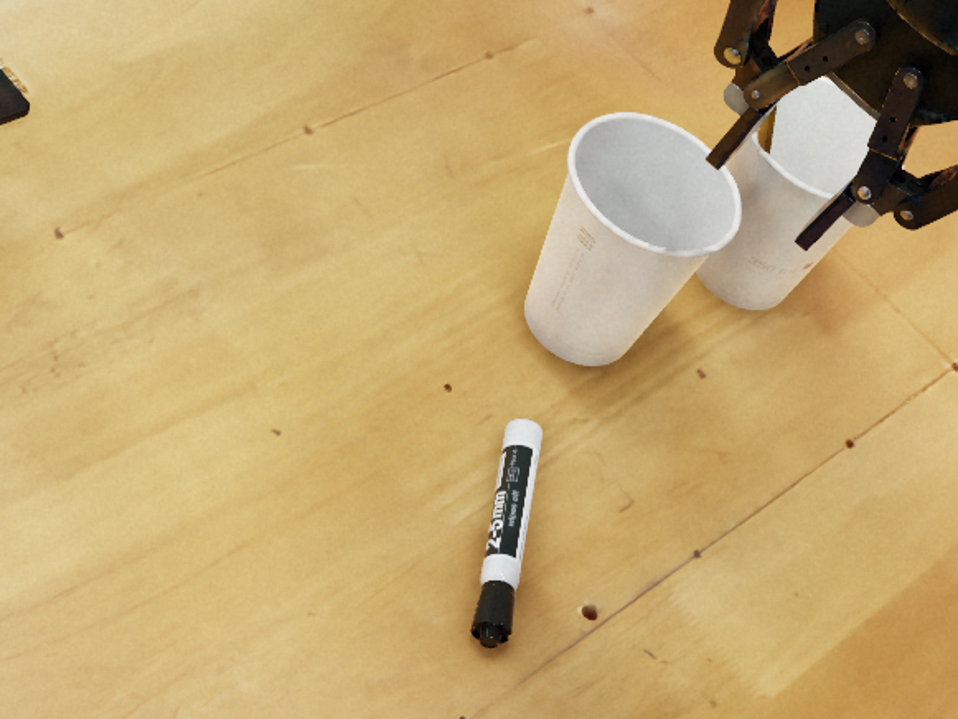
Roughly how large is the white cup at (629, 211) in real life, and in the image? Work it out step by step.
Real size: about 12.7 cm
Endpoints: (527, 321), (698, 139)
Size in the image = sqrt((698 - 527)^2 + (321 - 139)^2) = 250 px
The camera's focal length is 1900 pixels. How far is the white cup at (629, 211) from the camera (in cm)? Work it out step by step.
Distance = focal length * real size / size in the image = 1900 * 12.7 / 250 = 96.5 cm
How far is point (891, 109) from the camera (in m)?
0.739
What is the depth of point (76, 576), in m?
0.797
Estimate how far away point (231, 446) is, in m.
0.864
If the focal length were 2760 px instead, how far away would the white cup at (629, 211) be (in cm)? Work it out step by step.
Distance = focal length * real size / size in the image = 2760 * 12.7 / 250 = 140.2 cm
